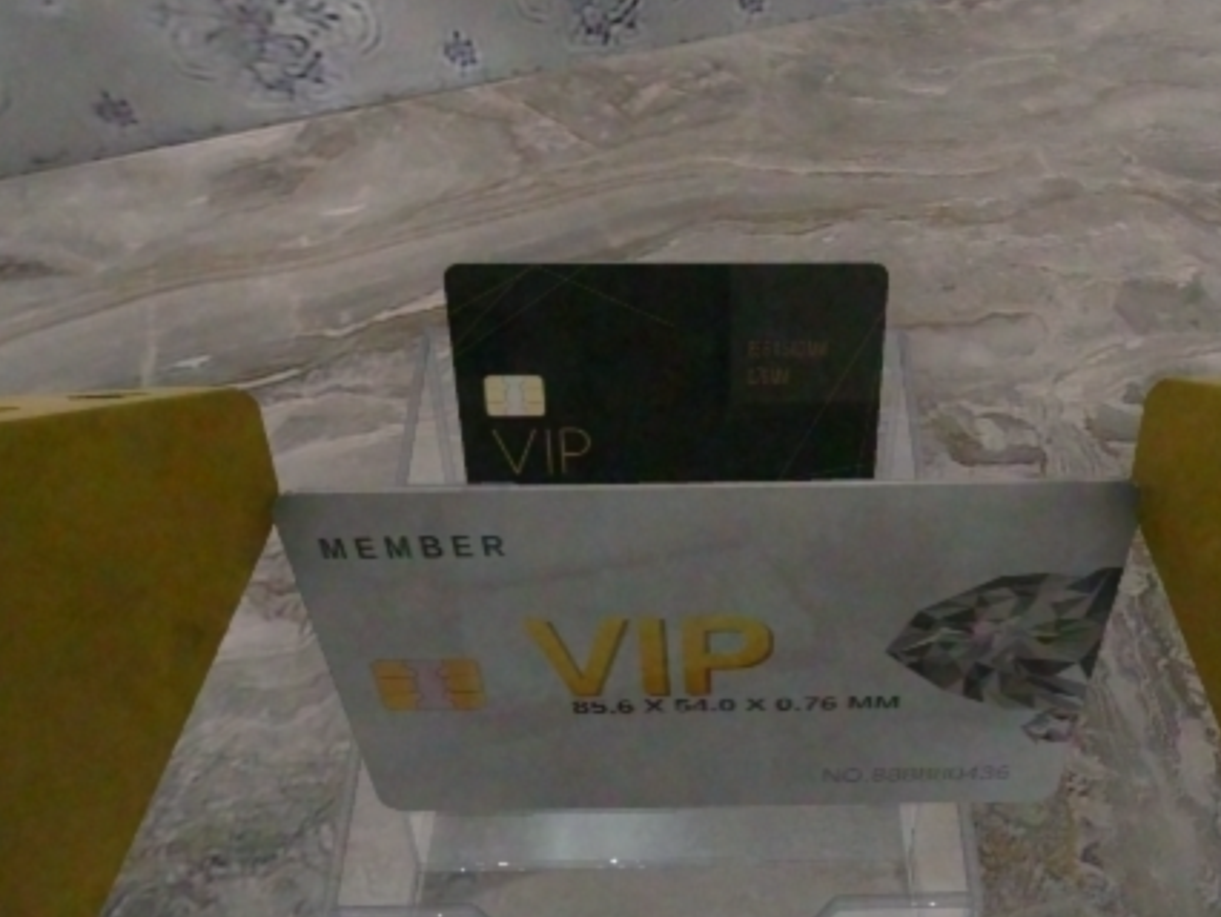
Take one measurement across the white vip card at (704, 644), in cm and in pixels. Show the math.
Actual size ≈ 8.6 cm
Edge pixels: (322, 650), (1103, 639)
Size in pixels = √((1103 - 322)² + (650 - 639)²) = 781 px
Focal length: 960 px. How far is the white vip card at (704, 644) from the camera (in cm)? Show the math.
Distance = focal length · actual size / size in pixels = 960 · 8.6 / 781 = 10.6 cm
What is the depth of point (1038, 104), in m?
0.36
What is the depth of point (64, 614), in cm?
6.6
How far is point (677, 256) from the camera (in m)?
0.30
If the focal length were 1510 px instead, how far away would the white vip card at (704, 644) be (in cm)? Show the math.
Distance = focal length · actual size / size in pixels = 1510 · 8.6 / 781 = 16.6 cm
